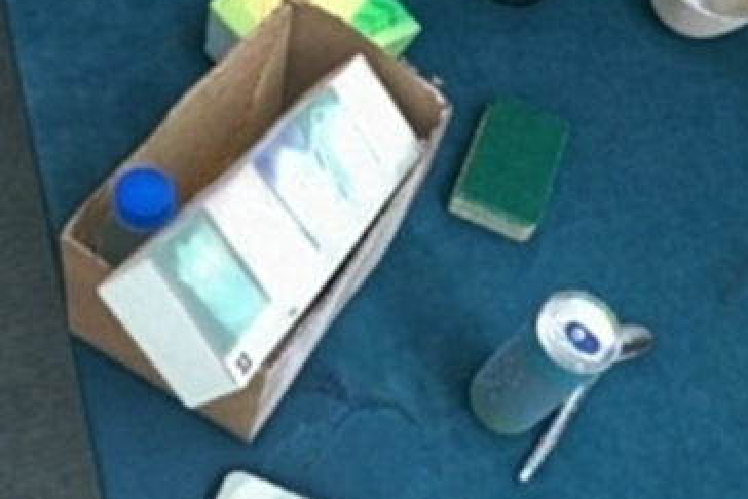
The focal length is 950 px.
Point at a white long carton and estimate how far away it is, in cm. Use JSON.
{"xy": [241, 276], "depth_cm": 46.2}
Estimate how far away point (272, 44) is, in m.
0.620
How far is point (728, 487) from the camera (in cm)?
70.9
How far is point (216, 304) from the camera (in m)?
0.444
